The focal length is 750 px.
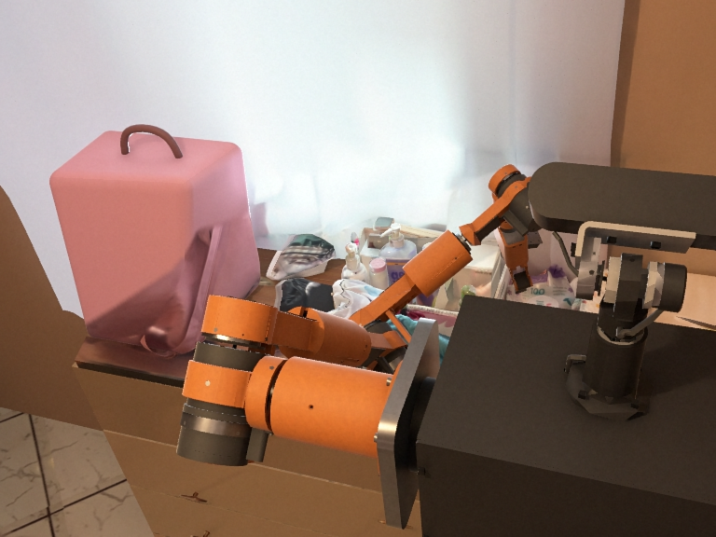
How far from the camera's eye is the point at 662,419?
577 millimetres

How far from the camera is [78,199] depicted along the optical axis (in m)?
1.45

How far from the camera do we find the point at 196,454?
2.407 ft

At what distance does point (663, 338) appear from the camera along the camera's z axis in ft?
2.11

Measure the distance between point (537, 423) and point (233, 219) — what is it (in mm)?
1043

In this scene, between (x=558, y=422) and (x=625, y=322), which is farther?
(x=558, y=422)

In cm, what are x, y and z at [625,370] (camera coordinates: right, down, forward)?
(20.1, 7.7, 56.4)

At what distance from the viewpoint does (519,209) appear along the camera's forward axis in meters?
1.09

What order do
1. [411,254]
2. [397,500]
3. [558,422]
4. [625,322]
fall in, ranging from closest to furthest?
[625,322] → [558,422] → [397,500] → [411,254]

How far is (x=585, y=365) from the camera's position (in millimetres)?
593

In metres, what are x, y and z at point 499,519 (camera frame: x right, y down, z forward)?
(0.116, 0.206, 0.613)

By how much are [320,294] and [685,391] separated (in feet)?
3.33

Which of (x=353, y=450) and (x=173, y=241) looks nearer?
(x=353, y=450)

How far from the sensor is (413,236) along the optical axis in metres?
1.61

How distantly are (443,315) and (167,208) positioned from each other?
561 millimetres

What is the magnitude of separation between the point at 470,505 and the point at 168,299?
1.01 metres

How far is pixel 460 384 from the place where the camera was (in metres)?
0.62
